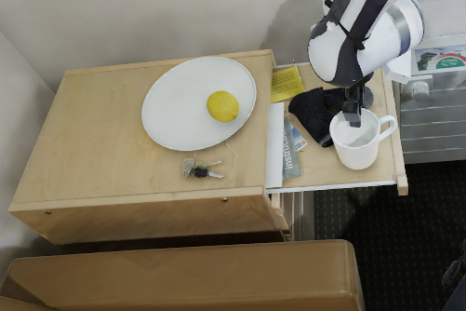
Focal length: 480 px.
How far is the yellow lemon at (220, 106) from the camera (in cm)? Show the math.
Actual span ≈ 6.9 cm
Opposite edges: (206, 106), (239, 106)
Span in pixels = 239 - 206 = 33 px
Depth = focal length * actual span / span in pixels = 480 * 6.9 / 33 = 100.4 cm
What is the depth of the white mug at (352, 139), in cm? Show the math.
Actual span ≈ 11.4 cm
Opposite edges: (340, 159), (371, 111)
Span in pixels = sqrt((371 - 340)^2 + (159 - 111)^2) = 57 px
Depth = focal length * actual span / span in pixels = 480 * 11.4 / 57 = 96.0 cm
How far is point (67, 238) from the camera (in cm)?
111.7
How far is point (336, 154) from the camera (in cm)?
101.7
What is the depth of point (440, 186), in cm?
167.4
